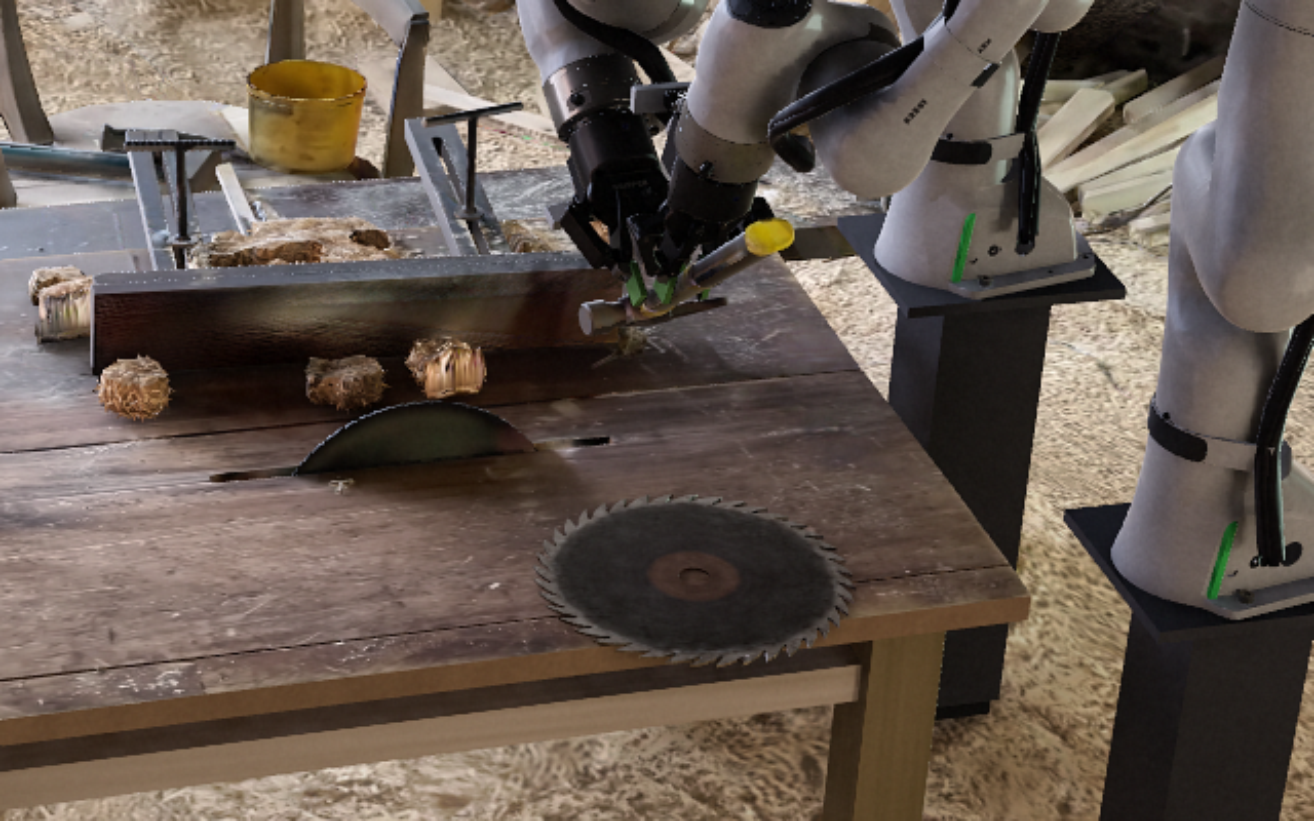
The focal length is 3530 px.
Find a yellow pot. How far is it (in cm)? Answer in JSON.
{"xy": [288, 122], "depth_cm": 438.0}
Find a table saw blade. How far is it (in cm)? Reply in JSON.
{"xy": [378, 434], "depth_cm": 318.3}
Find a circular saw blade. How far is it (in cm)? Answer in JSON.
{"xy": [742, 612], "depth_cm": 301.2}
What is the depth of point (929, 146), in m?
2.908
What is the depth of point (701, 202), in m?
3.031
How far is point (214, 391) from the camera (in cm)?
329.3
